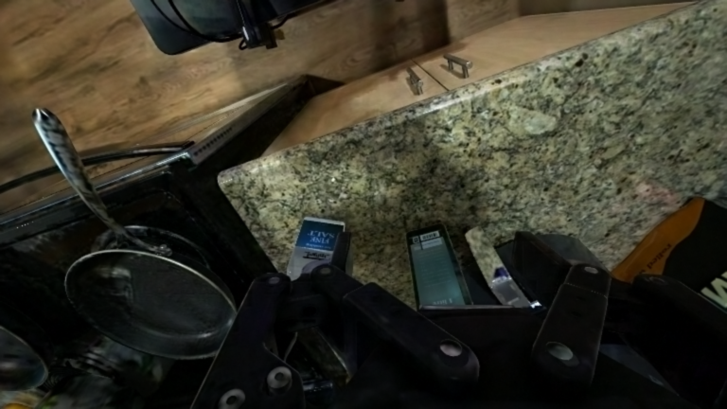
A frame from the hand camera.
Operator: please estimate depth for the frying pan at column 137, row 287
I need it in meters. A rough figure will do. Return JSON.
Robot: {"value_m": 0.51}
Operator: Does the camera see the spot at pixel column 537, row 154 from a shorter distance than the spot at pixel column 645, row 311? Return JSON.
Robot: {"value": false}
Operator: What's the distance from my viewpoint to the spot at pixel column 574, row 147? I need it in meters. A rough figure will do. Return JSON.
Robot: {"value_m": 0.42}
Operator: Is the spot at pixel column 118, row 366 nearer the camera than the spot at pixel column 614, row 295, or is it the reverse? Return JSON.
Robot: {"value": "spot at pixel column 614, row 295"}
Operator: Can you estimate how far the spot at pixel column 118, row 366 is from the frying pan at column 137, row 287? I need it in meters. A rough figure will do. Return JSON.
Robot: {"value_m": 0.35}
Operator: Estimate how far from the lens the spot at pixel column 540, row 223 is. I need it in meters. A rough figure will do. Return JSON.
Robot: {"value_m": 0.49}
